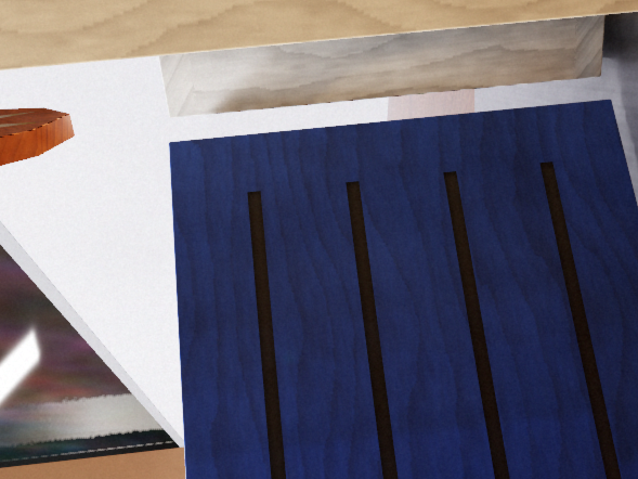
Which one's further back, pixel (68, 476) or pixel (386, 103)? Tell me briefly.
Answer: Farther: pixel (68, 476)
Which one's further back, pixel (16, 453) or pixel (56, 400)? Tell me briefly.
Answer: Farther: pixel (16, 453)
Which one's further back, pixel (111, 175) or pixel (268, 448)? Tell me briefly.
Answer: Farther: pixel (111, 175)
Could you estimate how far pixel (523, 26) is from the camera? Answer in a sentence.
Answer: That's 0.135 metres.
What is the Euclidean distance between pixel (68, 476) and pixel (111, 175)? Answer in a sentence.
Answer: They're about 0.915 metres apart.
